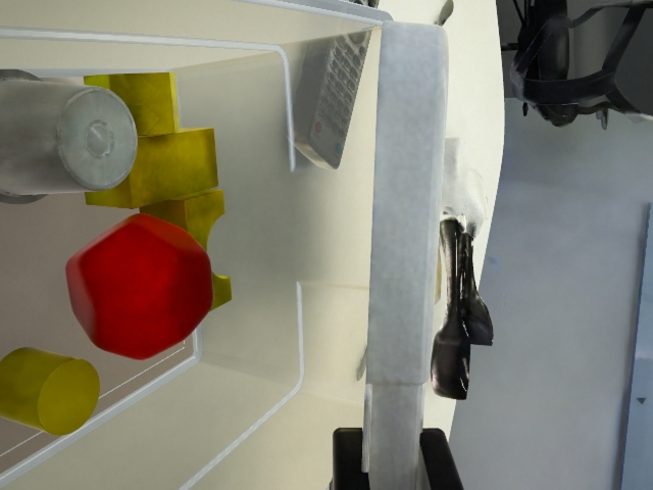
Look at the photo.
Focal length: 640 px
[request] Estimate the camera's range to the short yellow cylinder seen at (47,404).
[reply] 9.2 inches
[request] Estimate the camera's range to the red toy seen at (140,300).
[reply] 9.6 inches
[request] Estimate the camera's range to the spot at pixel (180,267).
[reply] 9.9 inches
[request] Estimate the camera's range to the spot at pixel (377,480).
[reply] 5.3 inches
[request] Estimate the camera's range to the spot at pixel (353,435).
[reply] 5.7 inches
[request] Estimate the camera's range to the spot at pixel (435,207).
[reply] 4.7 inches
